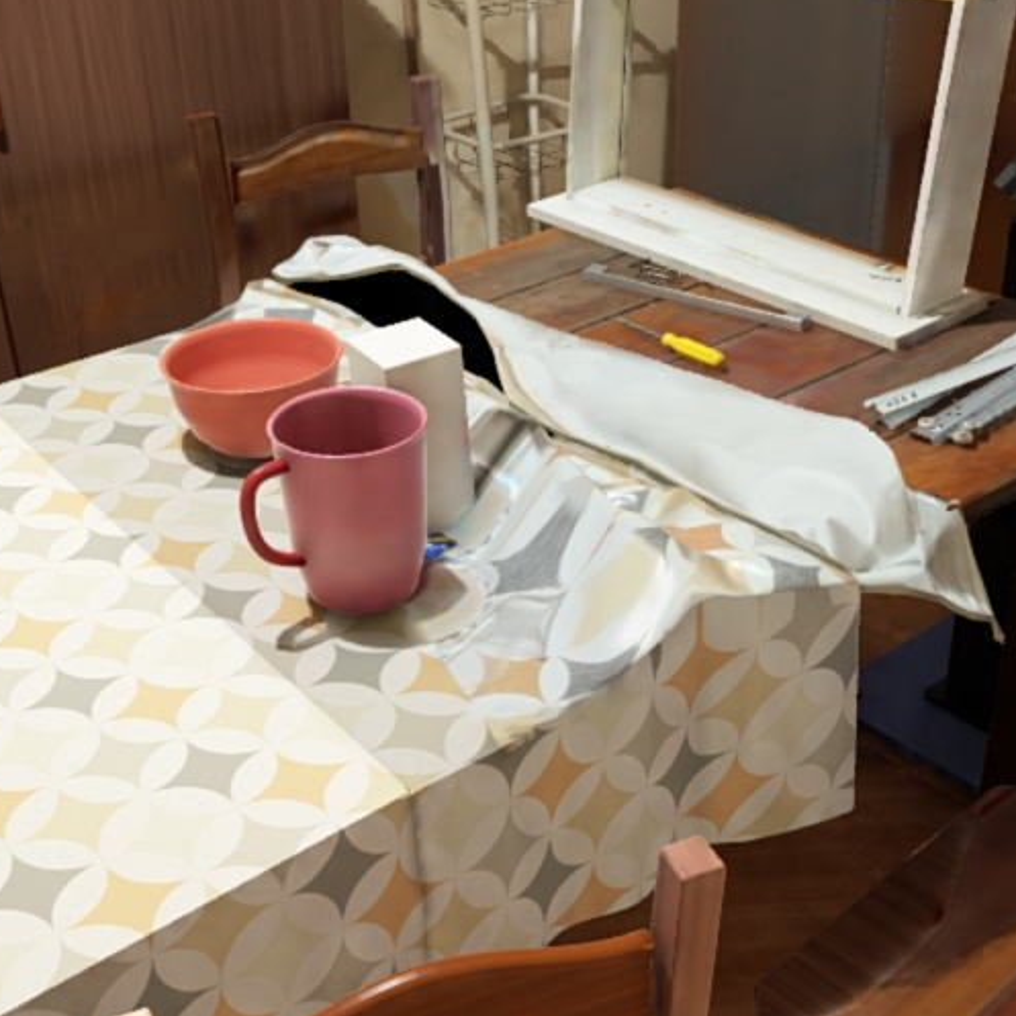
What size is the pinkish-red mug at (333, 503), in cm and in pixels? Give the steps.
Actual span ≈ 18.1 cm
Endpoints: (333, 386), (333, 611)
Apparent span = 611 - 386 = 225 px
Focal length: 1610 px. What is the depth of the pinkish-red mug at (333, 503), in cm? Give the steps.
Distance from the camera = focal length * actual span / apparent span = 1610 * 18.1 / 225 = 129.5 cm
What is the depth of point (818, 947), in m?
1.399
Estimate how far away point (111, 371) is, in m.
1.707
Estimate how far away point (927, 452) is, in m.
1.495
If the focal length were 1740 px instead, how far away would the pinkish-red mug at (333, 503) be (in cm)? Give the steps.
Distance from the camera = focal length * actual span / apparent span = 1740 * 18.1 / 225 = 140.0 cm
